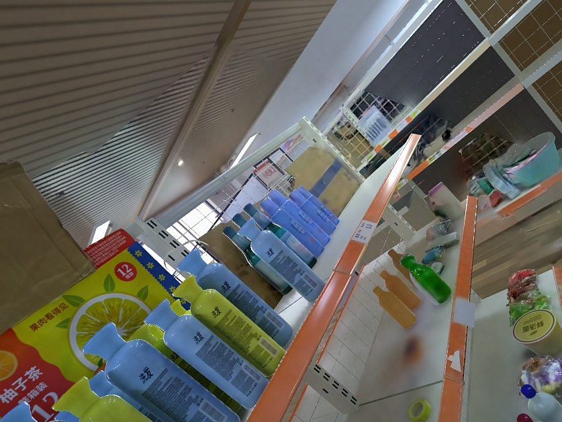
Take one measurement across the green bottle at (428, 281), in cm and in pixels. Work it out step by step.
Actual size ≈ 16.9 cm
Opposite edges: (402, 256), (446, 299)
Size in the image = √((446 − 402)² + (299 − 256)²) = 62 px
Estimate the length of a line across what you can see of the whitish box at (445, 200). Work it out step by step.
Actual size ≈ 14.8 cm
Opposite edges: (434, 187), (460, 216)
Size in the image = √((460 − 434)² + (216 − 187)²) = 39 px
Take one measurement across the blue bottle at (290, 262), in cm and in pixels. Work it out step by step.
Actual size ≈ 4.9 cm
Opposite edges: (279, 275), (297, 256)
Size in the image = √((297 − 279)² + (275 − 256)²) = 26 px
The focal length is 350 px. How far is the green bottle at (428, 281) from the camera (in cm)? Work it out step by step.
Distance from the camera = focal length × actual size / size in the image = 350 × 16.9 / 62 = 95.4 cm
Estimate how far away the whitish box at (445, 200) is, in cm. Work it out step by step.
Distance from the camera = focal length × actual size / size in the image = 350 × 14.8 / 39 = 132.8 cm
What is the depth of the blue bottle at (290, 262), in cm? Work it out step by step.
Distance from the camera = focal length × actual size / size in the image = 350 × 4.9 / 26 = 66.0 cm
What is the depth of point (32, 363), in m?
0.558
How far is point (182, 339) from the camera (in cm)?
46.0
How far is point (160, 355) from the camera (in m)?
0.453
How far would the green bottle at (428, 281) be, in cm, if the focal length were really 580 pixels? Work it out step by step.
Distance from the camera = focal length × actual size / size in the image = 580 × 16.9 / 62 = 158.1 cm
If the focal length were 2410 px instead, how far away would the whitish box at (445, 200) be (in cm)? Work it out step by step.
Distance from the camera = focal length × actual size / size in the image = 2410 × 14.8 / 39 = 914.6 cm
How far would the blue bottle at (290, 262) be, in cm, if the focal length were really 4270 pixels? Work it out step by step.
Distance from the camera = focal length × actual size / size in the image = 4270 × 4.9 / 26 = 804.7 cm
